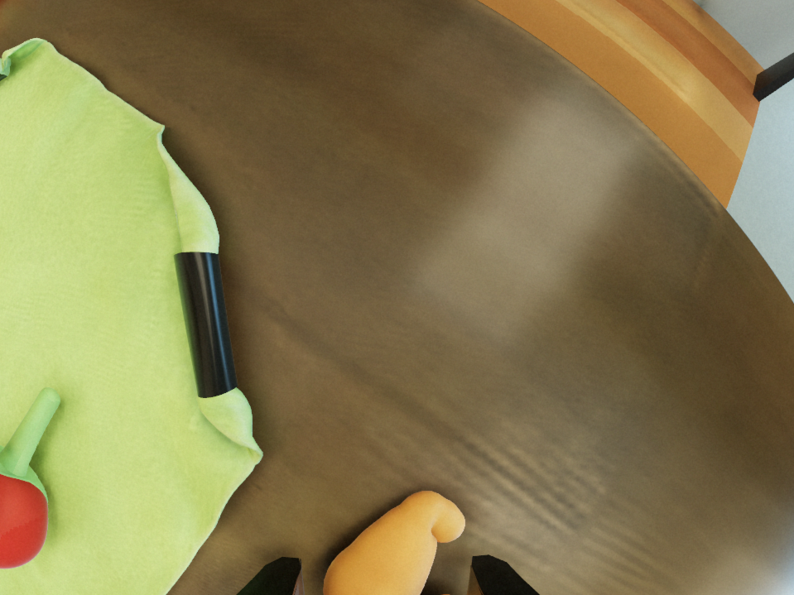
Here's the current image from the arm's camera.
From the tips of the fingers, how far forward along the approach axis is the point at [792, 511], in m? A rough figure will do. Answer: 0.01 m.
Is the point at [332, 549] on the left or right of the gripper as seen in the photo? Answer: Left.
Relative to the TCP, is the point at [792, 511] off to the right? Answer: Yes.
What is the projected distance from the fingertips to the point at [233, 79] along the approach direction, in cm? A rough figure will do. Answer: 1 cm.
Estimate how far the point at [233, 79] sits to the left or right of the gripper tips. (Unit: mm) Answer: 58 mm to the left.
